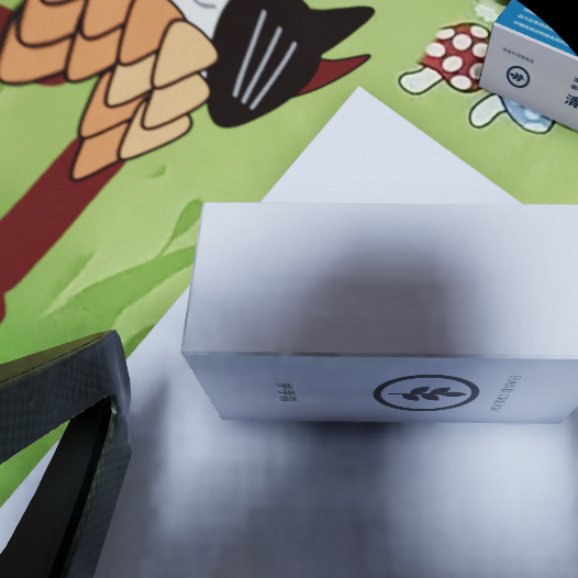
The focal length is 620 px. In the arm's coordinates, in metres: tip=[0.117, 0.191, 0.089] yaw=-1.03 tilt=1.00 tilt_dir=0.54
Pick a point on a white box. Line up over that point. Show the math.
White box: pixel (521, 274)
Where the gripper would land: (381, 436)
Offset right in the picture ≈ 0.026 m
Offset up in the picture ≈ 0.020 m
Picture right, in the arm's axes = (cos(yaw), sin(yaw)) = (cos(-1.03), sin(-1.03)) = (0.515, -0.857)
Picture up, in the arm's axes = (-sin(yaw), cos(yaw)) = (0.857, 0.515)
Move = offset right × picture right + offset up × picture up = 0.026 × (0.515, -0.857) + 0.020 × (0.857, 0.515) = (0.031, -0.012) m
Target = tip + move = (0.117, 0.191) + (0.031, -0.012) = (0.148, 0.179) m
Distance to move = √(0.031² + (-0.012)²) = 0.033 m
Lined up before moving (within 0.02 m)? 0.033 ≥ 0.02, so no
